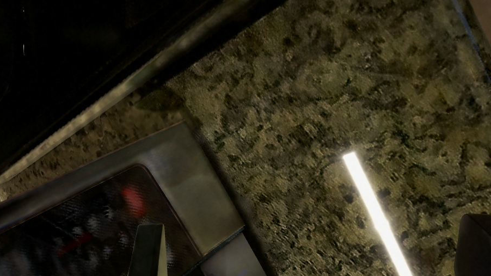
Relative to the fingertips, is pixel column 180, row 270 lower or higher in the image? Lower.
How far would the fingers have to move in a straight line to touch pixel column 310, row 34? 0.216 metres.
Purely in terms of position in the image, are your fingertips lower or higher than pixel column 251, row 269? Higher.
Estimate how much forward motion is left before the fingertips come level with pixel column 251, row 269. 0.208 metres.
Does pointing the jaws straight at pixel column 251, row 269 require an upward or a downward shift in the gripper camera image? Down.
